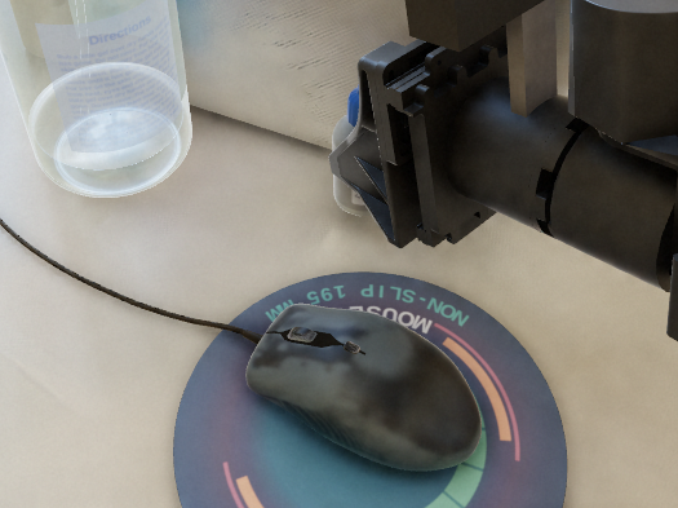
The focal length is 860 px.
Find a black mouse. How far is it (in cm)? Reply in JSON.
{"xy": [376, 414], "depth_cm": 39.5}
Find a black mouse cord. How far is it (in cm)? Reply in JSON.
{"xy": [168, 314], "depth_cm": 46.5}
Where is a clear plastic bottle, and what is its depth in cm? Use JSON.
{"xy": [84, 48], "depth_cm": 42.7}
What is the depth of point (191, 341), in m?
0.458
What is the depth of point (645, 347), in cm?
46.7
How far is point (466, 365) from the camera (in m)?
0.452
